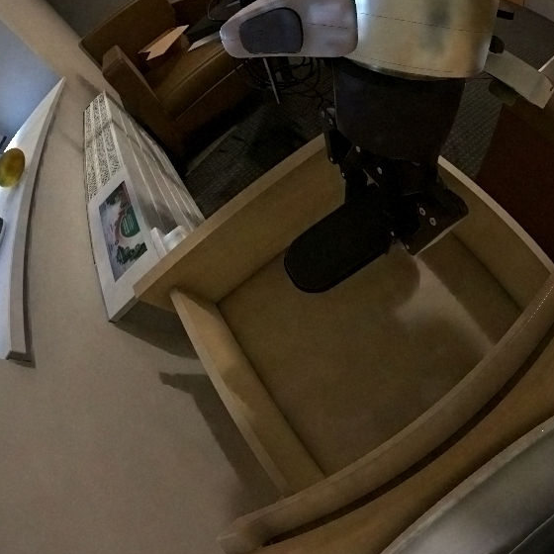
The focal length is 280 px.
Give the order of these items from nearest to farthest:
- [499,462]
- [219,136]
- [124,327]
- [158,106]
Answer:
[499,462] → [124,327] → [158,106] → [219,136]

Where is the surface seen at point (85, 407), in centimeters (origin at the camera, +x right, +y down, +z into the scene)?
(-20.6, 14.1, 22.8)

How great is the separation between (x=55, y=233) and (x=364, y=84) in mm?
470

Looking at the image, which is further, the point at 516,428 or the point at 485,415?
the point at 485,415

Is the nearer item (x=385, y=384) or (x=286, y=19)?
(x=286, y=19)

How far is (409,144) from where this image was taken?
0.12 metres

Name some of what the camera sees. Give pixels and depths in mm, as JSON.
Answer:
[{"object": "black glasses case", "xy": [362, 230], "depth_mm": 237}, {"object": "yellow lemon", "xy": [9, 175], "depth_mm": 292}]

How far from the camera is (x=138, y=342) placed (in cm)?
39.8

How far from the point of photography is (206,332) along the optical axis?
11.20 inches

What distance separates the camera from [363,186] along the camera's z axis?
250 mm

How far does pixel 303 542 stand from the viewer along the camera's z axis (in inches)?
4.09

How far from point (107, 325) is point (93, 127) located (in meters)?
0.71

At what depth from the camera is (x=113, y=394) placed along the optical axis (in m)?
0.28

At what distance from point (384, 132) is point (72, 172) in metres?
0.68

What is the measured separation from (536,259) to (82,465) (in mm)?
469

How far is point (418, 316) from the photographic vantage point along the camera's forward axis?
0.29m

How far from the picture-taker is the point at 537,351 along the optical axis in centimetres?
12.0

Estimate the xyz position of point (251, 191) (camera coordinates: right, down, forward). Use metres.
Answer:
(-0.025, -0.086, 0.269)
